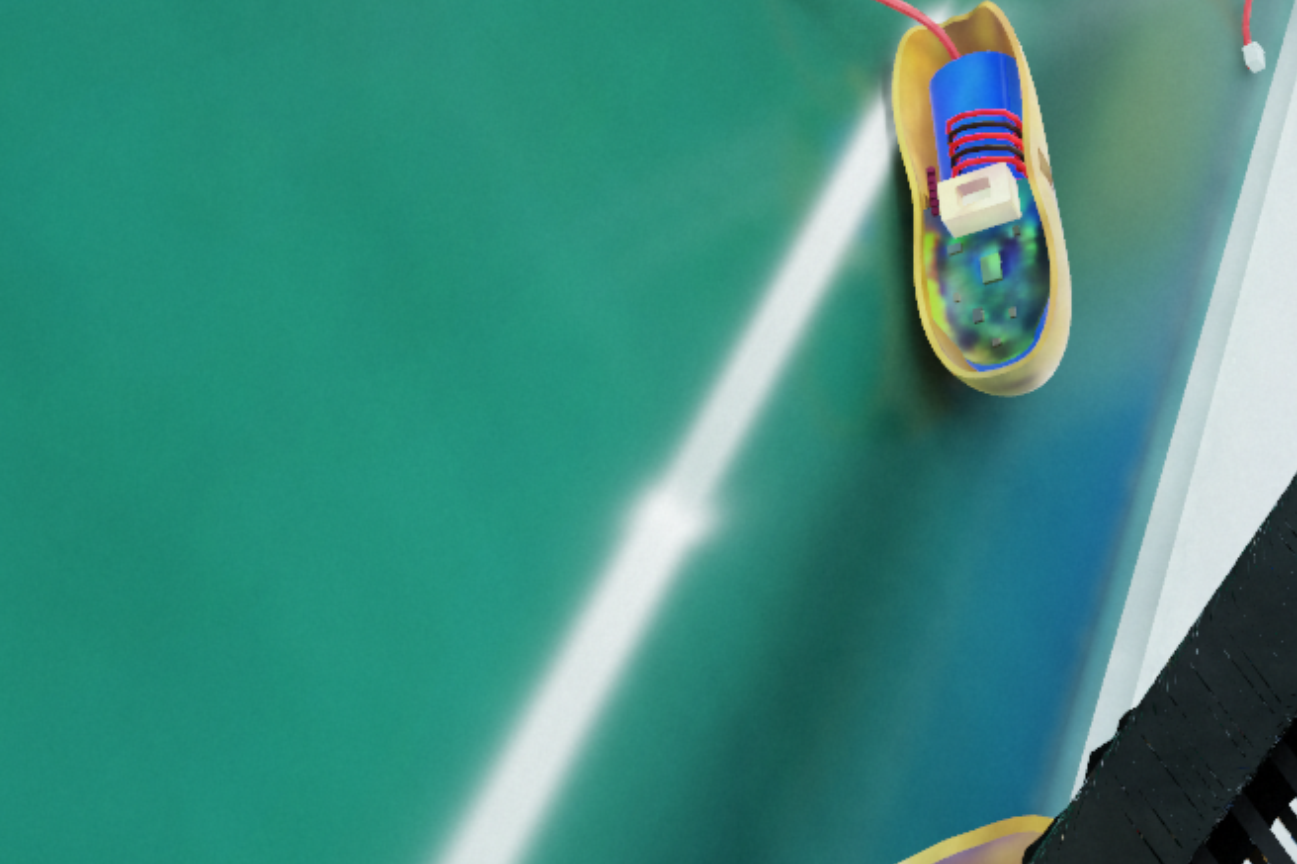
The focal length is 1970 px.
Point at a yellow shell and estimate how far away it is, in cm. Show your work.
Pixel: (999, 153)
Edges: (913, 208), (1053, 191)
Size in pixels = sqrt((1053 - 913)**2 + (208 - 191)**2) = 141 px
Actual size ~ 2.9 cm
Depth = focal length * actual size / size in pixels = 1970 * 2.9 / 141 = 40.5 cm
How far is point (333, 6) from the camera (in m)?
0.304
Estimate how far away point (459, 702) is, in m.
0.285
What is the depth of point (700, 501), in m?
0.342
